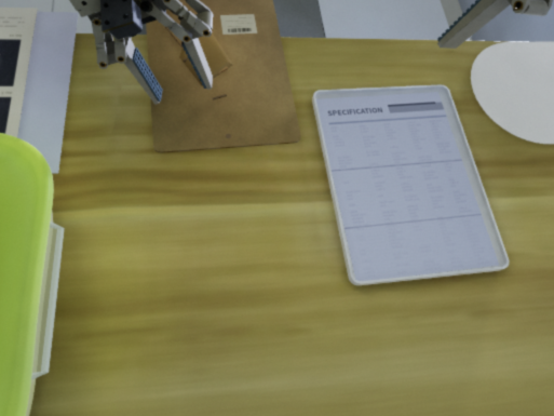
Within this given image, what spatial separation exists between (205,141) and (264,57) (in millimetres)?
132

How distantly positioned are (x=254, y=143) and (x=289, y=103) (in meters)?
0.067

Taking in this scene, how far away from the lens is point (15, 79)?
1.672 feet

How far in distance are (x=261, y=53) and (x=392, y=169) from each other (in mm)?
203

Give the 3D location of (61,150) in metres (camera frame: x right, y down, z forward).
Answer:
(-0.220, -0.060, 0.491)

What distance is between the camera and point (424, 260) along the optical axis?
19.72 inches

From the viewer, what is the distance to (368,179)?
525 millimetres

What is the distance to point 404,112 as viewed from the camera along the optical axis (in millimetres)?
563

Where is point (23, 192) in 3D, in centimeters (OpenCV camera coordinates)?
(-20.9, -1.4, 39.9)

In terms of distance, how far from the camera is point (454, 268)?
1.649 ft

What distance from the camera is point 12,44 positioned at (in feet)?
1.719

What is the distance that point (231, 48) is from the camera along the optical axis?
568 millimetres

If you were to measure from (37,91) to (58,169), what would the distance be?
9.8cm

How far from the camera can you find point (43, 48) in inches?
20.92
